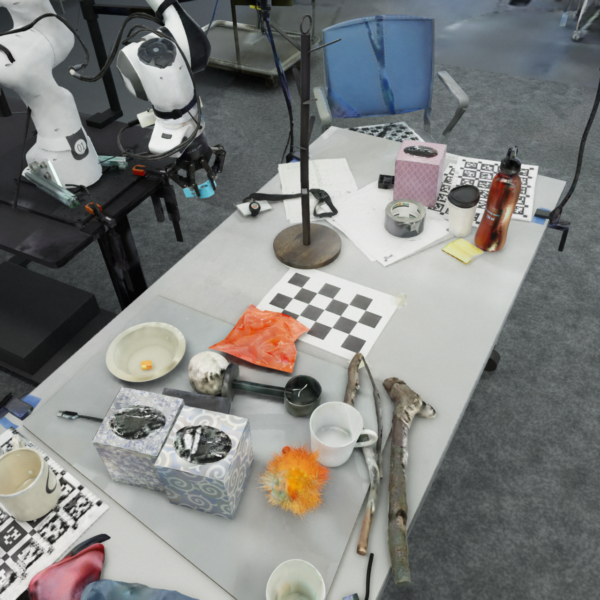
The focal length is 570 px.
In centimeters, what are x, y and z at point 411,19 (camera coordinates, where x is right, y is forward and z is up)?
(44.5, 228.8, 112.2)

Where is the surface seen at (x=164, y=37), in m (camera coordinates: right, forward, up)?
(-0.249, 1.051, 0.483)

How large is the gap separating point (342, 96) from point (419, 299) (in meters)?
1.361

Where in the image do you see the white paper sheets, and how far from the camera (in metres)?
[370, 209], 1.535 metres

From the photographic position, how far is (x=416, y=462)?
99.1 centimetres

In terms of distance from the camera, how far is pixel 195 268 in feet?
4.569

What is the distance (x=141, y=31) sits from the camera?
1059 millimetres

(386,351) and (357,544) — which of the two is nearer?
(357,544)

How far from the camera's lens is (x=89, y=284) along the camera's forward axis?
2.495 m

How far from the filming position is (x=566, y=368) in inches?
81.19

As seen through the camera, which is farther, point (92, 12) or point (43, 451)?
point (92, 12)

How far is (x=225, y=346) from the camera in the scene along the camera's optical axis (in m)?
1.157

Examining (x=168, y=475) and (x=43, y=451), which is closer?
(x=168, y=475)

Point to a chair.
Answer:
[365, 68]

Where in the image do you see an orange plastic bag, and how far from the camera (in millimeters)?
(273, 329), 1211 millimeters

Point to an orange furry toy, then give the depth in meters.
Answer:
(299, 489), 0.876 meters

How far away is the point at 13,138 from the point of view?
5.774 ft

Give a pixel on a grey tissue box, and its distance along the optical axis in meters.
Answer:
[191,474], 0.840 meters

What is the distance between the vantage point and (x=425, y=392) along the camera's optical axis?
1098 mm

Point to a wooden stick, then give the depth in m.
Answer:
(396, 533), 0.874 m

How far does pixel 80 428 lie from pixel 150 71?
657mm

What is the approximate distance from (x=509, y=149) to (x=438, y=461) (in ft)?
2.225

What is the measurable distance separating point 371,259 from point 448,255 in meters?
0.186
